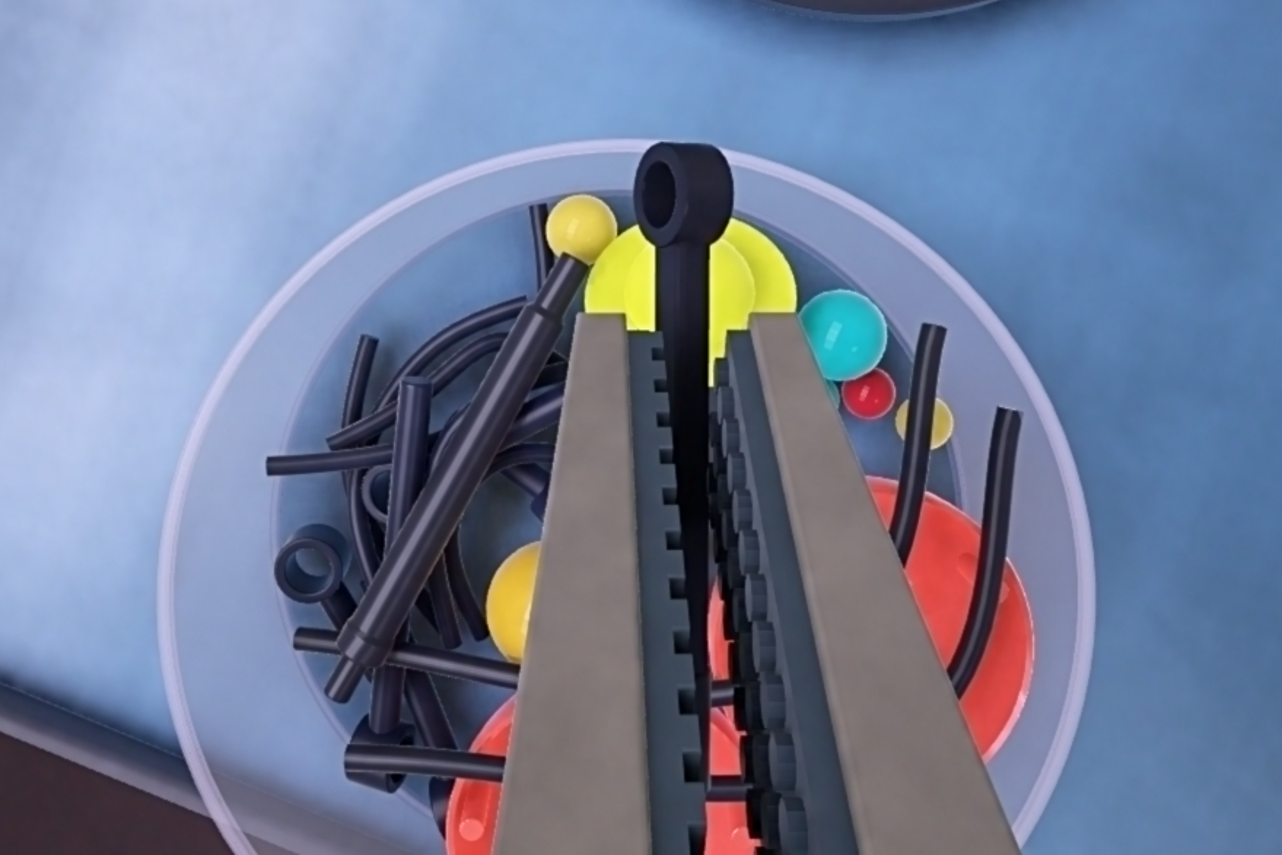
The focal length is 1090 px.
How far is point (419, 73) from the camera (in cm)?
18.0
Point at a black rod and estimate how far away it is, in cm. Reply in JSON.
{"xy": [401, 578], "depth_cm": 16.2}
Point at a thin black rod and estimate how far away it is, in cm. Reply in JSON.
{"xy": [449, 629], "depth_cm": 17.4}
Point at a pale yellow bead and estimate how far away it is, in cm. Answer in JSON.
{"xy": [581, 221], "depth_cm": 16.8}
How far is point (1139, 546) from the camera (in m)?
0.185
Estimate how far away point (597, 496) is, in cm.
7.6
